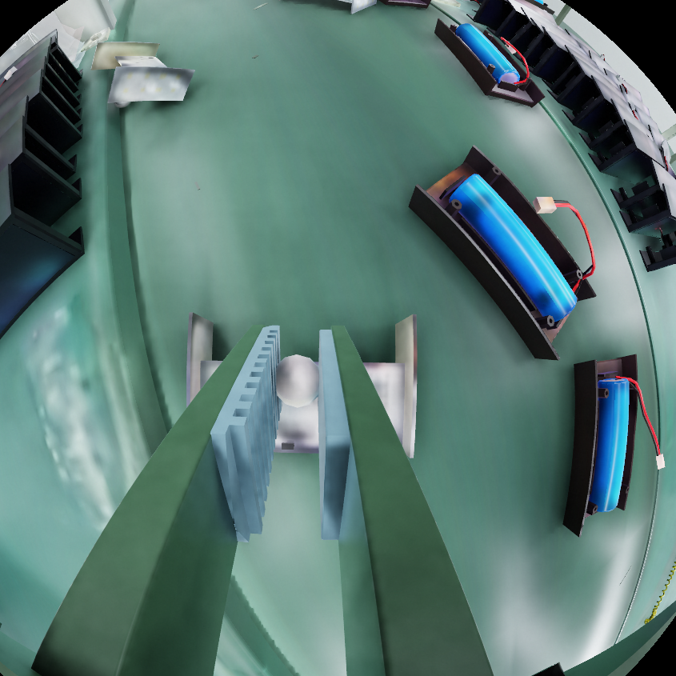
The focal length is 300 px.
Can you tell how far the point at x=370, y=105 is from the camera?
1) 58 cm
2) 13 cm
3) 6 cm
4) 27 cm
2) 13 cm
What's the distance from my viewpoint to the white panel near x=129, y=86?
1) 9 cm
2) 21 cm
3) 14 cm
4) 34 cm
1) 9 cm
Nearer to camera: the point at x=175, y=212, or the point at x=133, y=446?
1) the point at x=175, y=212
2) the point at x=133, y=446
2) the point at x=133, y=446
